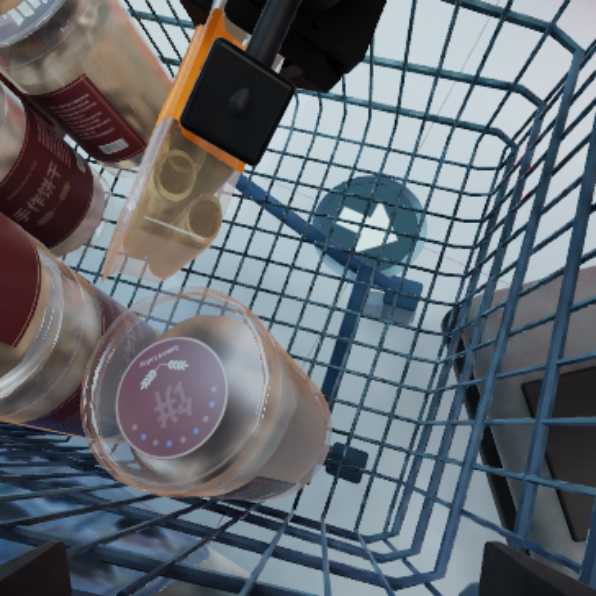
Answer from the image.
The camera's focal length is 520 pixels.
I need to know which is nearer the camera, the spot at pixel (x=568, y=225) or the spot at pixel (x=549, y=413).
the spot at pixel (x=549, y=413)
Distance of the spot at pixel (x=97, y=516) from camera < 40 centimetres? True or false?
false
How far is the spot at pixel (x=15, y=318) from where the picture was taken?
26.5 centimetres
How far into the scene is the spot at pixel (x=537, y=213), counting from the camera?
30.3 centimetres
